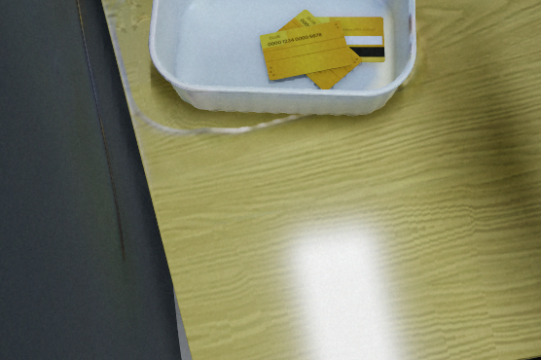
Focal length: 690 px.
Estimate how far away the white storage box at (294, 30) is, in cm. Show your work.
Actual span ≈ 25.6 cm
Endpoints: (149, 30), (415, 30)
Apparent span = 415 − 149 = 266 px
Depth = focal length × actual span ÷ apparent span = 690 × 25.6 ÷ 266 = 66.4 cm
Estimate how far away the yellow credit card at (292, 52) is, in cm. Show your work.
Actual span ≈ 8.6 cm
Endpoints: (264, 58), (346, 42)
Apparent span = √((346 − 264)² + (58 − 42)²) = 84 px
Depth = focal length × actual span ÷ apparent span = 690 × 8.6 ÷ 84 = 70.6 cm
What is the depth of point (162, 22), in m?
0.68
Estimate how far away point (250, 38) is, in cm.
72.4
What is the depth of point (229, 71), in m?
0.71
